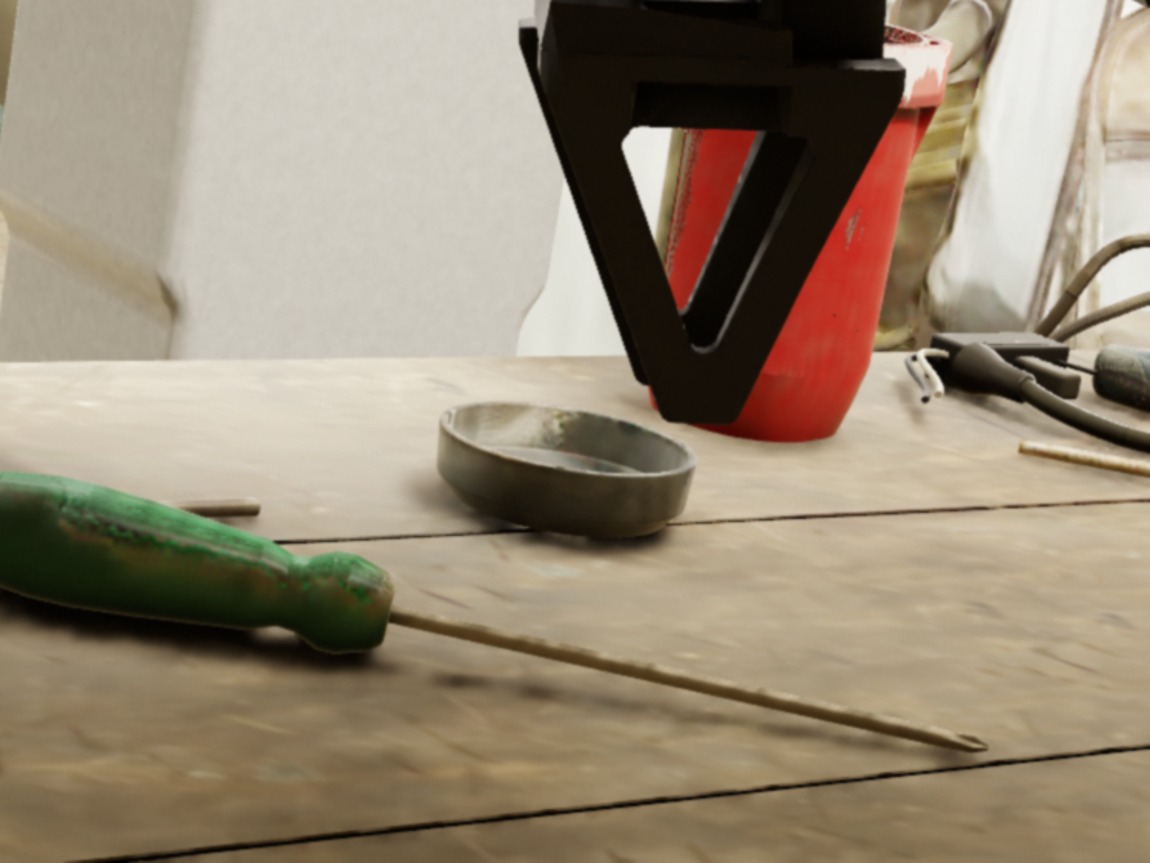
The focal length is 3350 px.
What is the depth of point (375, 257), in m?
1.32
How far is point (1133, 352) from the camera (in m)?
1.02
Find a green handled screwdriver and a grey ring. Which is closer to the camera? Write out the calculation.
Green handled screwdriver: pixel (23, 527), depth ~ 67.2 cm
Grey ring: pixel (542, 469), depth ~ 77.8 cm
Depths: 67.2 < 77.8
Closer to the camera: green handled screwdriver
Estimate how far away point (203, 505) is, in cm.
75.6
